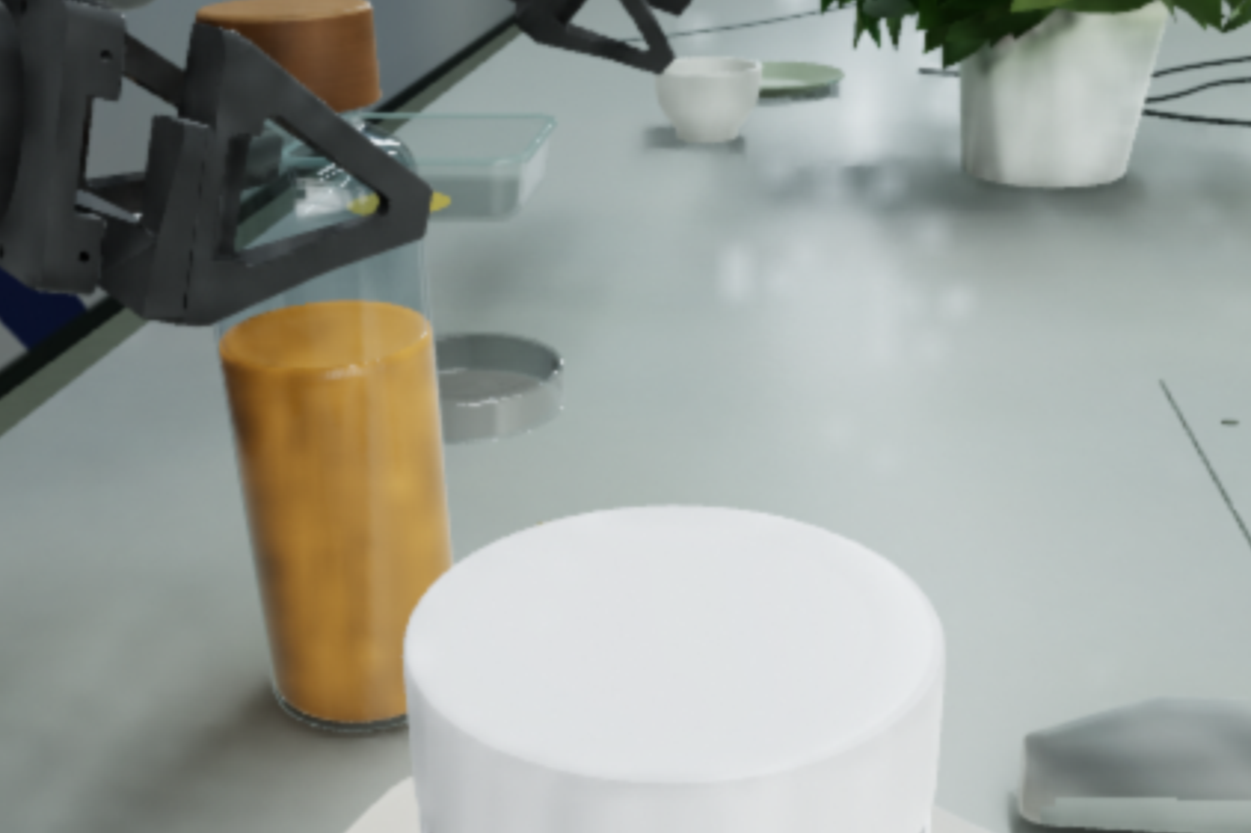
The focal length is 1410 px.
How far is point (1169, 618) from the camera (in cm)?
52.5
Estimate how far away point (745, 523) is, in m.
0.12
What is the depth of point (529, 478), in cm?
64.7
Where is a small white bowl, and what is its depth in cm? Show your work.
Location: (692, 108)
Opposite edges: (658, 99), (755, 99)
Apparent size = 755 - 658 = 97 px
Real size ≈ 8.5 cm
Depth = focal length * real size / apparent size = 1410 * 8.5 / 97 = 123.6 cm
